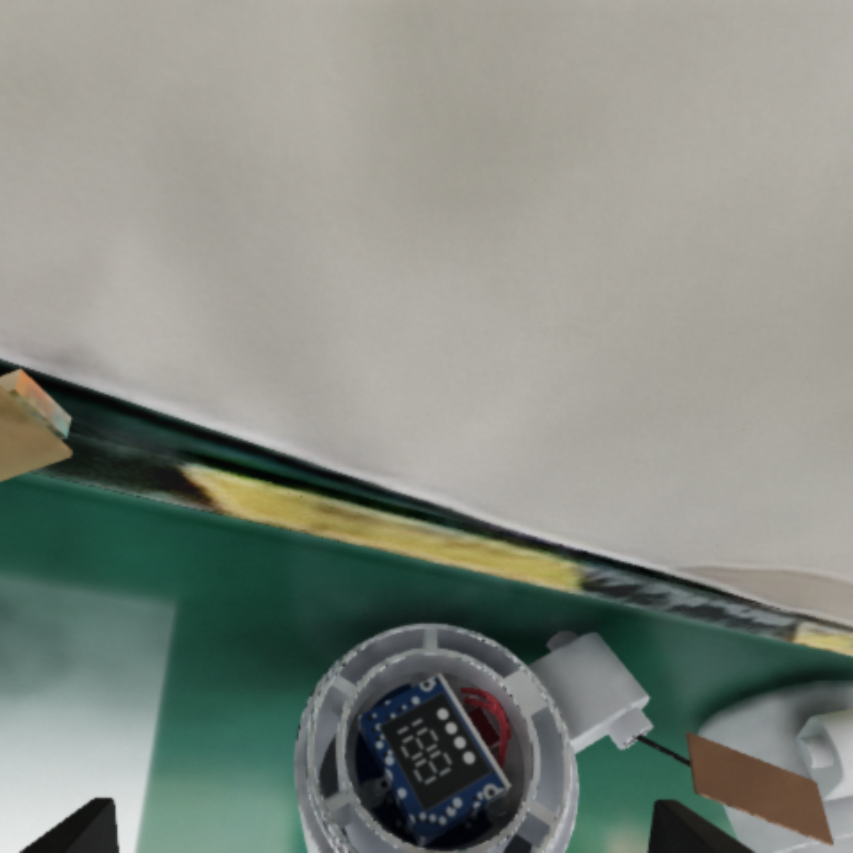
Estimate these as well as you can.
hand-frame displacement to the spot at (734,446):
0.060 m right; 0.053 m up; 0.028 m forward.
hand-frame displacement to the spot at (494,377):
0.016 m right; 0.067 m up; 0.012 m forward.
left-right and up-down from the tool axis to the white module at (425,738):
0.010 m right; 0.011 m down.
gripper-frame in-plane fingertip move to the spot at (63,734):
0.086 m left; 0.046 m down.
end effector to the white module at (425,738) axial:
0.036 m.
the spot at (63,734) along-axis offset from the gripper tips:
0.080 m.
